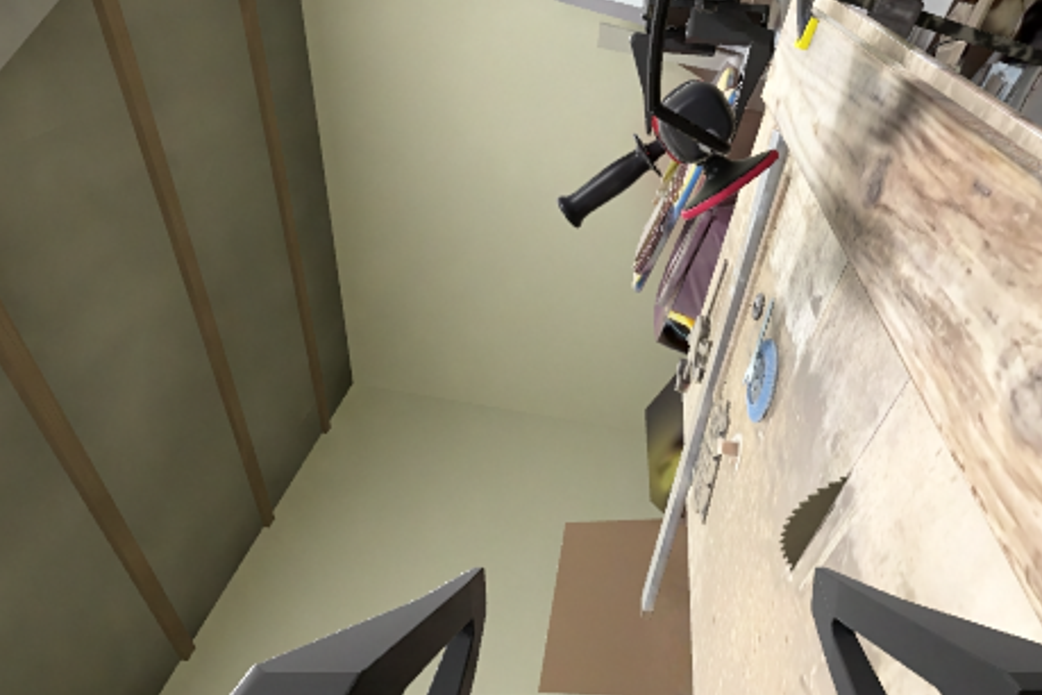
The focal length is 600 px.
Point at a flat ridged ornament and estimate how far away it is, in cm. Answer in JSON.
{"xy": [702, 475], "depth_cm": 101.3}
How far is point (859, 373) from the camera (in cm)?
52.3
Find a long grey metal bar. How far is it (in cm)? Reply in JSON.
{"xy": [688, 450], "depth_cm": 107.6}
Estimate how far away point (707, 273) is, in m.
1.59
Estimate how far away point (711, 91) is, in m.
0.40
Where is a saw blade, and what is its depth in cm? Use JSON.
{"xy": [804, 518], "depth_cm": 54.5}
